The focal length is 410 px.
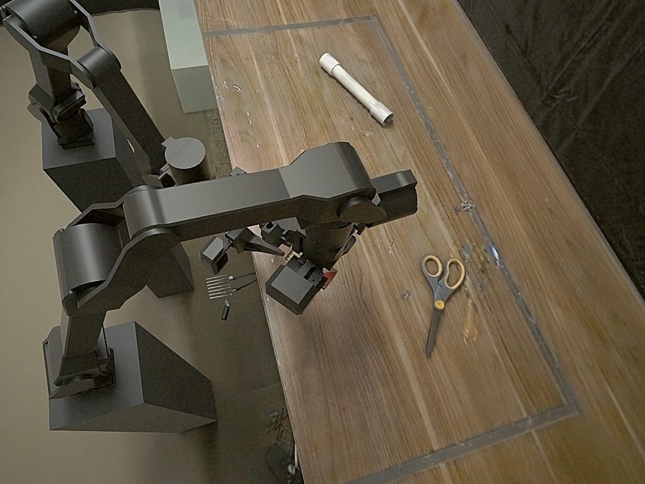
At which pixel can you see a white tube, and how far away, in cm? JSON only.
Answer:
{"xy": [375, 109], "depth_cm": 93.8}

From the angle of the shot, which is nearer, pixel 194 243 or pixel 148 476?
pixel 148 476

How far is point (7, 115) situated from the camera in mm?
1908

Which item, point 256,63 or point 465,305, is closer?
point 465,305

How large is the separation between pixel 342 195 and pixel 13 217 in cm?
185.1

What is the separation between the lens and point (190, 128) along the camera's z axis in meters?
1.975

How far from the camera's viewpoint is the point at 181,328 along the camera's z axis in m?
1.567

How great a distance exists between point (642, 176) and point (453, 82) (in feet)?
1.541

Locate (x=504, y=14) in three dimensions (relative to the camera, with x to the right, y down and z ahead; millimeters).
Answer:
(456, -569, 1021)

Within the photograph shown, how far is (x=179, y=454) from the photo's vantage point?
1387 mm

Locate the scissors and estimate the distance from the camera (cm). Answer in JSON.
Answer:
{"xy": [441, 287], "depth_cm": 77.8}

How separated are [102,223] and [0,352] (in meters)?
1.497

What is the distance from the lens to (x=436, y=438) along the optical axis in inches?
26.61

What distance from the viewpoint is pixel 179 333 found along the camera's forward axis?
1558 millimetres

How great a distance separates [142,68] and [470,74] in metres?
1.750

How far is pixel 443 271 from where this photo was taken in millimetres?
807

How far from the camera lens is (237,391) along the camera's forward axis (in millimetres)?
1489

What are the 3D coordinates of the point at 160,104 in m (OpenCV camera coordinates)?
(-0.801, -0.682, 2.020)

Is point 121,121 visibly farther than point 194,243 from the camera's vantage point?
No
